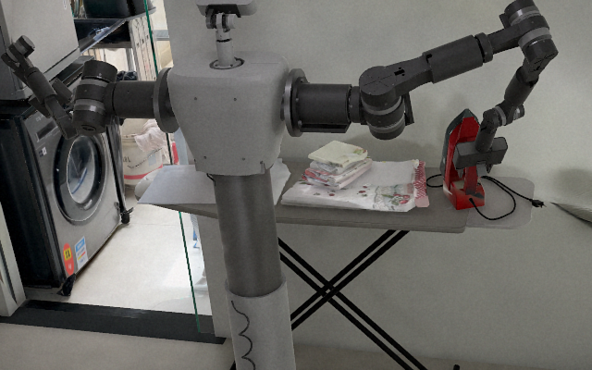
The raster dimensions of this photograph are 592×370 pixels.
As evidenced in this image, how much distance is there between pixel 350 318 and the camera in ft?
10.82

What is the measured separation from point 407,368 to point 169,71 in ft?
4.94

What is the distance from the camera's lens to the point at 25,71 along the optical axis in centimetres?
299.0

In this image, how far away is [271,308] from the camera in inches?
104.52

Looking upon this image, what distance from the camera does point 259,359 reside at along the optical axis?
2720 millimetres

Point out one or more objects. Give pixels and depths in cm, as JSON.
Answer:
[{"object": "folded cream towel", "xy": [339, 150], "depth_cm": 309.7}, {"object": "green edged glass panel", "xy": [193, 242], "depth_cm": 371.4}, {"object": "black iron cord", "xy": [536, 202], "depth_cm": 291.1}]

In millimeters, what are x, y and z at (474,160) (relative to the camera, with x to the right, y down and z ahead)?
(518, -71, 2715)

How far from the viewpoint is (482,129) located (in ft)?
8.54

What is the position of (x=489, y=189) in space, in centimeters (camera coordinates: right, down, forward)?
(62.9, 1.4, 304.4)

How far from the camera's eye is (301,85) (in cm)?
237.3

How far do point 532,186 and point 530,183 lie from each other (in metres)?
0.02

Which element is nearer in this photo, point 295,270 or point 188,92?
point 188,92

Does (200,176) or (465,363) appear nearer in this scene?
(200,176)

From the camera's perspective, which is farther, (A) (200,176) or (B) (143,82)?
(A) (200,176)

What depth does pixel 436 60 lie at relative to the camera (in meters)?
2.25

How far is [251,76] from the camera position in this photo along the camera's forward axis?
2.31 metres

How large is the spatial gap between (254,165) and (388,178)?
0.78 m

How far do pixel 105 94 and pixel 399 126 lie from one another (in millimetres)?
788
